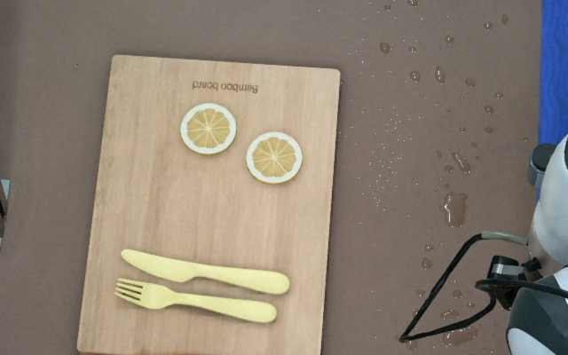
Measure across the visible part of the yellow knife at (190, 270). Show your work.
True size: about 16.5 cm
Edge pixels: (126, 261), (289, 286)
Size in the image = sqrt((289 - 126)^2 + (286 - 261)^2) = 165 px
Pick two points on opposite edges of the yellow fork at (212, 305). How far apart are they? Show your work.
True size: about 15.9 cm
Edge pixels: (117, 290), (275, 316)
Size in the image = sqrt((275 - 117)^2 + (316 - 290)^2) = 160 px
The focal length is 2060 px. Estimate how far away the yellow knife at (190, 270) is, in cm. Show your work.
Distance = focal length * true size / size in the image = 2060 * 16.5 / 165 = 206.0 cm
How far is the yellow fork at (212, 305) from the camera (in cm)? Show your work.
Distance = focal length * true size / size in the image = 2060 * 15.9 / 160 = 204.7 cm
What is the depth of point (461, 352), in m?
2.037
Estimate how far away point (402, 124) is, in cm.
213.9
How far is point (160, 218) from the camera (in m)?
2.078
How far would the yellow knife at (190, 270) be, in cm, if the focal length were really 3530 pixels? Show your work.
Distance = focal length * true size / size in the image = 3530 * 16.5 / 165 = 353.0 cm
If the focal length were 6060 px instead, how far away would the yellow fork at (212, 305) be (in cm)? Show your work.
Distance = focal length * true size / size in the image = 6060 * 15.9 / 160 = 602.2 cm
